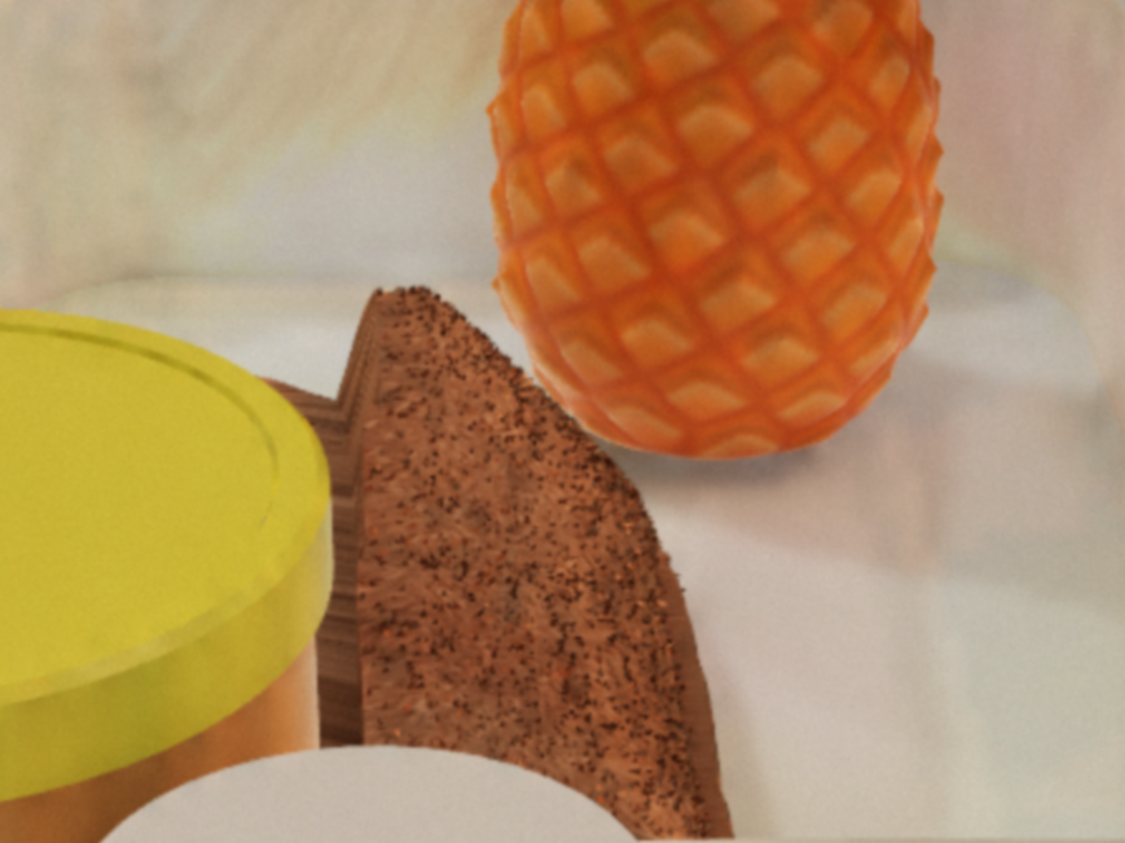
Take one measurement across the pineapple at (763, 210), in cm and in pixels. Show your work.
True size: about 8.7 cm
Opposite edges: (493, 210), (941, 210)
Size in the image = 941 - 493 = 448 px
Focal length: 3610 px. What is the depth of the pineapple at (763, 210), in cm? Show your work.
Distance from the camera = focal length * true size / size in the image = 3610 * 8.7 / 448 = 70.1 cm
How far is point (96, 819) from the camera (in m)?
0.270
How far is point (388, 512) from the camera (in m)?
0.601
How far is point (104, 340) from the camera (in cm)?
31.3
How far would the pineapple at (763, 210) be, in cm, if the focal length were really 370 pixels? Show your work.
Distance from the camera = focal length * true size / size in the image = 370 * 8.7 / 448 = 7.2 cm
